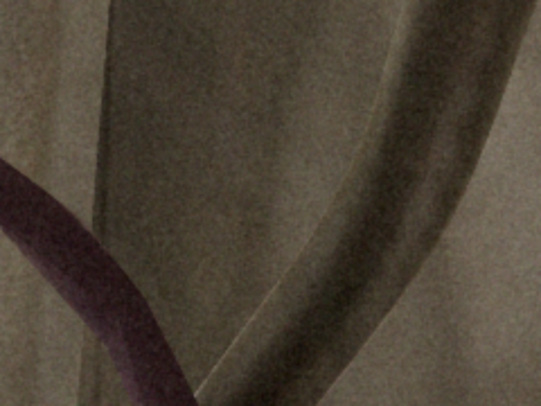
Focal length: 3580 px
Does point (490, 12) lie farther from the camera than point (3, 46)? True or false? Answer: false
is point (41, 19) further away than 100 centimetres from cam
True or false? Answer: false
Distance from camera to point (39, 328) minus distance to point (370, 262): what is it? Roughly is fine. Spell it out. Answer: twenty-two centimetres
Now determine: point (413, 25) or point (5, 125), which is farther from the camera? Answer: point (5, 125)
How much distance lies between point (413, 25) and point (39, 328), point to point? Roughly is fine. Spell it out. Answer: twenty-seven centimetres
